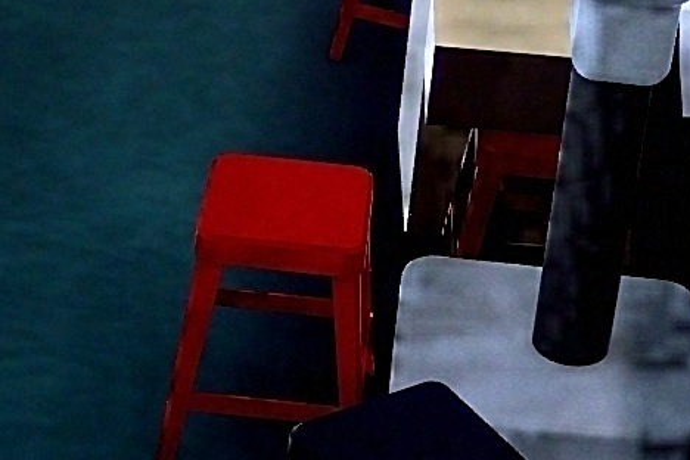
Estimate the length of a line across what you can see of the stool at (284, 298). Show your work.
True size ≈ 43.7 cm
Opposite edges: (263, 418), (309, 160)
Size in pixels = √((309 − 263)² + (418 − 160)²) = 262 px
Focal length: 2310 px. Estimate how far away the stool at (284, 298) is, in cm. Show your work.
Distance from the camera = focal length × true size ÷ size in pixels = 2310 × 43.7 ÷ 262 = 385.3 cm
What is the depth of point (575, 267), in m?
3.720
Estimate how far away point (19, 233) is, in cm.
445.5
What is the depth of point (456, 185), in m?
4.481
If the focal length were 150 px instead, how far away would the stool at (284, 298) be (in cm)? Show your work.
Distance from the camera = focal length × true size ÷ size in pixels = 150 × 43.7 ÷ 262 = 25.0 cm
